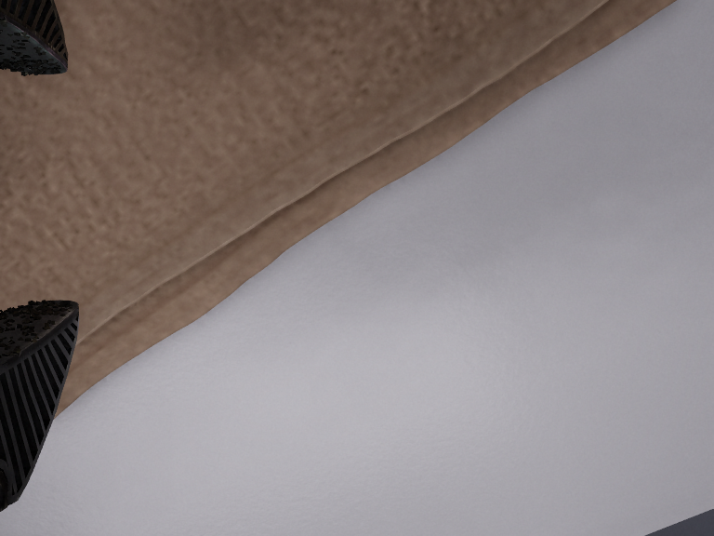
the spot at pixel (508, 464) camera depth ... 32.3 centimetres
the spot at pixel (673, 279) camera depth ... 28.9 centimetres
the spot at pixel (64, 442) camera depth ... 30.3 centimetres
